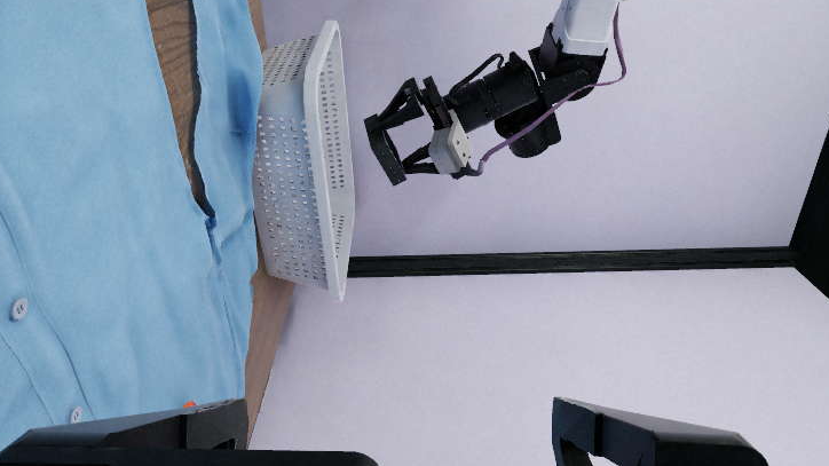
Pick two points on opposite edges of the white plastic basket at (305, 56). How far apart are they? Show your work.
Real size ≈ 33.6 cm
Edges: (290, 42), (311, 286)
Size in pixels = sqrt((311 - 290)^2 + (286 - 42)^2) = 245 px
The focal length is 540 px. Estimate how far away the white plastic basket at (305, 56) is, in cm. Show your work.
Distance from the camera = focal length * real size / size in pixels = 540 * 33.6 / 245 = 74.1 cm
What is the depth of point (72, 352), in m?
0.324
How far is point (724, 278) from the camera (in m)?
1.003
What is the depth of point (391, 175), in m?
0.695
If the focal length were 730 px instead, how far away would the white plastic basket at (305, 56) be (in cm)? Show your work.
Distance from the camera = focal length * real size / size in pixels = 730 * 33.6 / 245 = 100.1 cm
